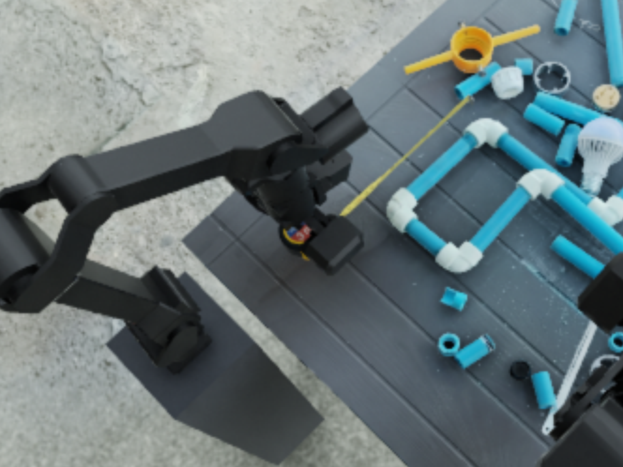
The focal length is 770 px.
Prompt: How far back from the lens is the blue pipe assembly at x=545, y=179 in cm? Answer in a sentence.
Response: The camera is separated from the blue pipe assembly at x=545, y=179 by 95.7 centimetres.

Prompt: Looking at this photo, what's the depth of the white led bulb at x=593, y=141 in cm? Answer in a sentence.
Response: The picture puts the white led bulb at x=593, y=141 at a depth of 96.2 centimetres.

Prompt: distance from camera to point x=44, y=329 in cm? Answer in a sentence.
Response: Point x=44, y=329 lies at roughly 178.4 centimetres from the camera.

Prompt: Please report the distance between the lens and the long blue pipe at x=612, y=19. (Unit: cm) Answer in a sentence.
Response: The picture puts the long blue pipe at x=612, y=19 at a depth of 106.3 centimetres.

Prompt: the depth at point x=490, y=27 in cm? Answer in a sentence.
Response: Along the camera's viewing axis, point x=490, y=27 is 111.3 centimetres out.

Prompt: Find the depth of point x=488, y=53. (Unit: cm) Answer in a sentence.
Response: Point x=488, y=53 sits 105.3 centimetres from the camera.

Prompt: Is it the case that point x=10, y=346 lies farther from the camera than point x=597, y=75? (Y/N)
Response: Y

